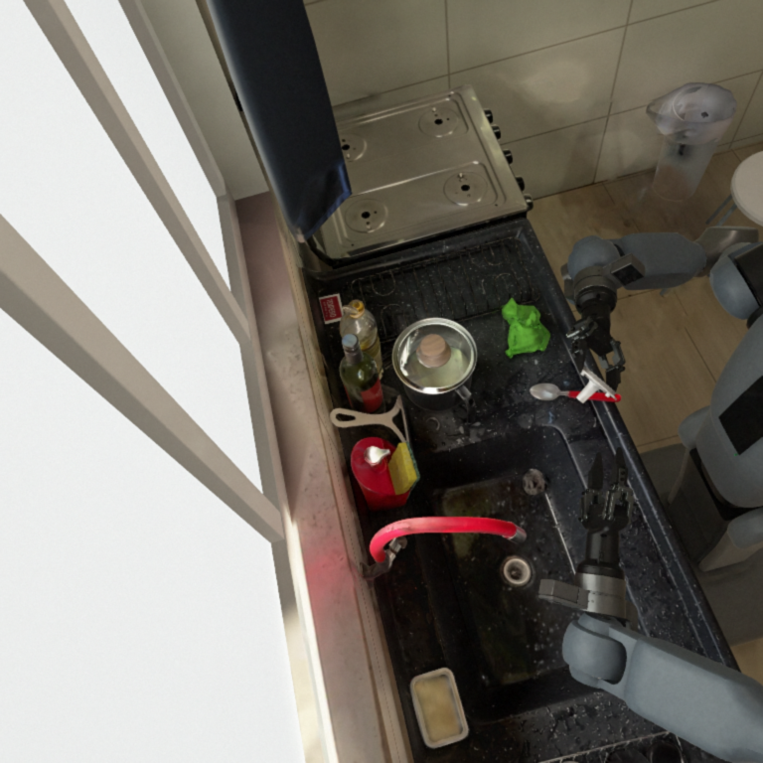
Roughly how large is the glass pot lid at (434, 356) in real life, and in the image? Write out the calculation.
Real size ≈ 17.2 cm
Endpoints: (392, 356), (476, 356)
Size in the image = 476 - 392 = 84 px
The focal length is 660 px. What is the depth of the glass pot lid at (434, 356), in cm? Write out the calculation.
Distance from the camera = focal length × real size / size in the image = 660 × 17.2 / 84 = 135.1 cm
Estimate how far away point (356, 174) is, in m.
1.765
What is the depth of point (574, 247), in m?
1.248
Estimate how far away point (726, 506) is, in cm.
128.3
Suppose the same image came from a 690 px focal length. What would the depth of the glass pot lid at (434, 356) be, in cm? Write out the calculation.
Distance from the camera = focal length × real size / size in the image = 690 × 17.2 / 84 = 141.3 cm
